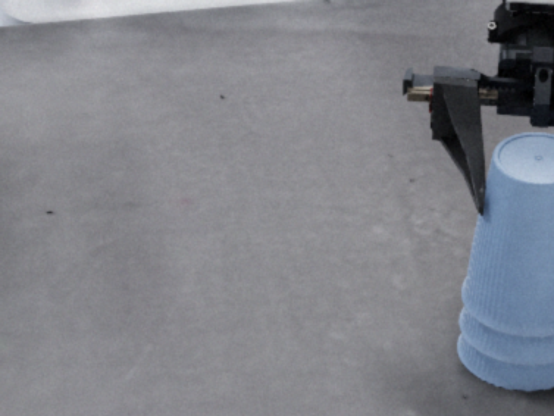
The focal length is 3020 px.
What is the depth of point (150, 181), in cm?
206.1
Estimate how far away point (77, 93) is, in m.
2.14
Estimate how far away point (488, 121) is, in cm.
215.4
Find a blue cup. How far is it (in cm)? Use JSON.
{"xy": [535, 300], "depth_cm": 187.0}
